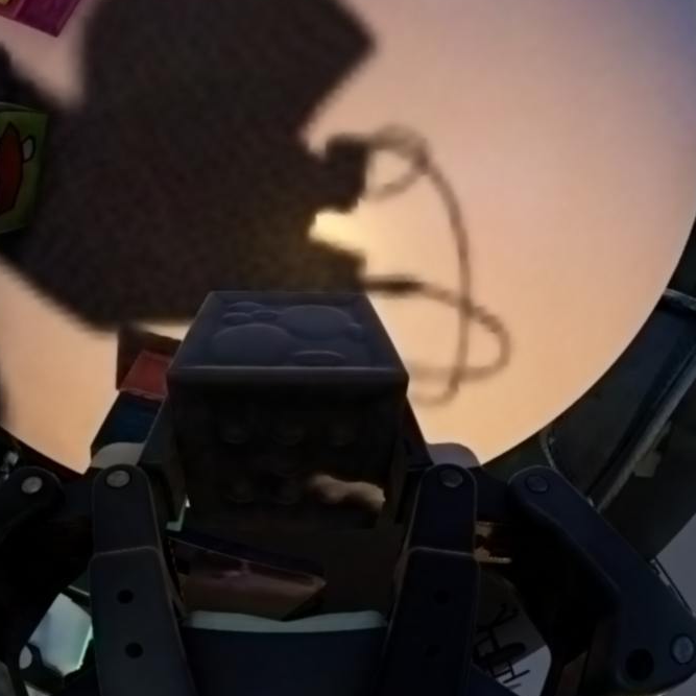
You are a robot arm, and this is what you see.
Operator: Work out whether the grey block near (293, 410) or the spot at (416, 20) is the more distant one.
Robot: The spot at (416, 20) is farther.
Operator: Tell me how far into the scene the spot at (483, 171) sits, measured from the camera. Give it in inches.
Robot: I'd estimate 9.6 inches.
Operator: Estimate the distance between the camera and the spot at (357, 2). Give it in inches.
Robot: Estimated at 7.0 inches.
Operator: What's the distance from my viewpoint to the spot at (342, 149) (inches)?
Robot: About 8.8 inches.
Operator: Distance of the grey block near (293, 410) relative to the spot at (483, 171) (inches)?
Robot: They're about 9.0 inches apart.
